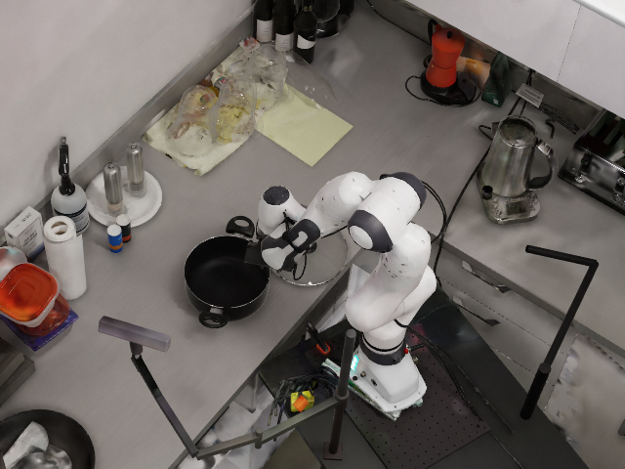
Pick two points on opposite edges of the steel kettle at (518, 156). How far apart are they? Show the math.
True size ≈ 20.9 cm
Edge pixels: (488, 151), (558, 164)
Apparent size = √((558 - 488)² + (164 - 151)²) = 71 px
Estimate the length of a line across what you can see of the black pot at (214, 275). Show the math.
True size ≈ 25.8 cm
Edge pixels: (211, 237), (242, 319)
Apparent size = √((242 - 211)² + (319 - 237)²) = 88 px
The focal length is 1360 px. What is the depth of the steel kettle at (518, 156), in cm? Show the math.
Depth = focal length · true size / apparent size = 1360 · 20.9 / 71 = 400.3 cm
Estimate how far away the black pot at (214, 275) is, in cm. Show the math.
Depth = focal length · true size / apparent size = 1360 · 25.8 / 88 = 398.7 cm
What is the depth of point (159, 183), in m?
4.087
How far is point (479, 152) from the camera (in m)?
4.229
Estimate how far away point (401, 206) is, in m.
3.123
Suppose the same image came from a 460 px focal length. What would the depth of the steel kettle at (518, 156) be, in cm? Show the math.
Depth = focal length · true size / apparent size = 460 · 20.9 / 71 = 135.4 cm
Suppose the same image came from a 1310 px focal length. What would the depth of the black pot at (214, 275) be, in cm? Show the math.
Depth = focal length · true size / apparent size = 1310 · 25.8 / 88 = 384.1 cm
